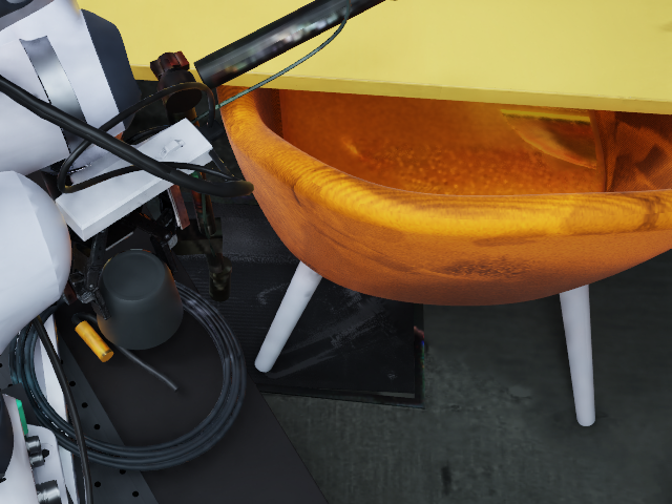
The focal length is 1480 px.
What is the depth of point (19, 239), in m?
0.953
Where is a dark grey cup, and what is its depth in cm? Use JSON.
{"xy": [150, 312], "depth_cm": 133.7}
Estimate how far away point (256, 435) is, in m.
1.385
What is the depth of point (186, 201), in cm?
236.0
